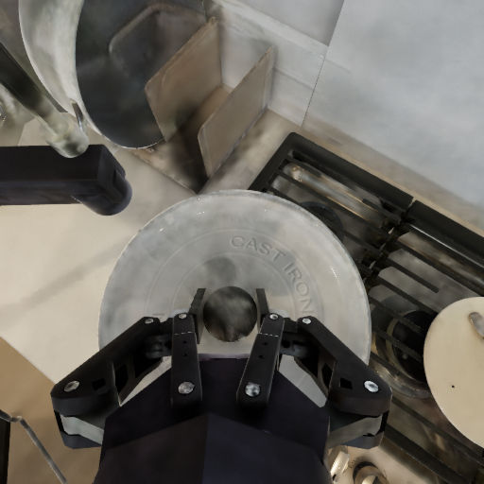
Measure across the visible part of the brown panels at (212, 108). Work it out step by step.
Physical span ≈ 18.0 cm
Edge pixels: (161, 67), (245, 134)
Apparent span = √((245 − 161)² + (134 − 67)²) = 107 px
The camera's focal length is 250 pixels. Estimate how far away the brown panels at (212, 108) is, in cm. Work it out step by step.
Distance = focal length × physical span / apparent span = 250 × 18.0 / 107 = 42.1 cm
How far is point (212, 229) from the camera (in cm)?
23.5
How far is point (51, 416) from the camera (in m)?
1.202
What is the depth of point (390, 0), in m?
0.286
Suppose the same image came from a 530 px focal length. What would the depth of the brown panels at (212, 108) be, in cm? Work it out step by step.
Distance = focal length × physical span / apparent span = 530 × 18.0 / 107 = 89.2 cm
